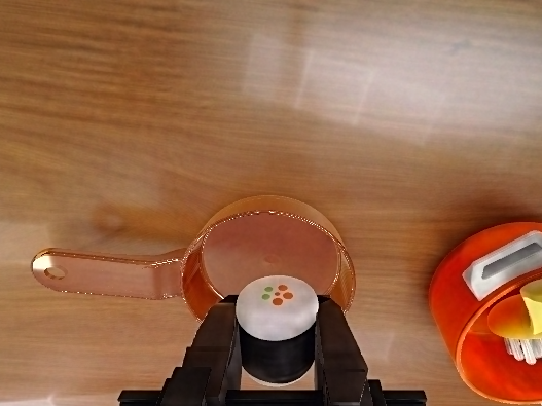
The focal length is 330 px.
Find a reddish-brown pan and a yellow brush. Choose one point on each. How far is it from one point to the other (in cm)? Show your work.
Reddish-brown pan: pixel (268, 245), depth: about 16.9 cm
Yellow brush: pixel (541, 338), depth: about 15.3 cm
Difference across the image: about 13.5 cm
Depth difference = 16.9 - 15.3 = 1.6 cm
Straight-line distance = sqrt(difference across the image^2 + depth difference^2) = sqrt(13.5^2 + 1.6^2) = 13.6 cm
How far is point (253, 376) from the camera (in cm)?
12.8
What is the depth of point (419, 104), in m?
0.141
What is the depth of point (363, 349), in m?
0.206
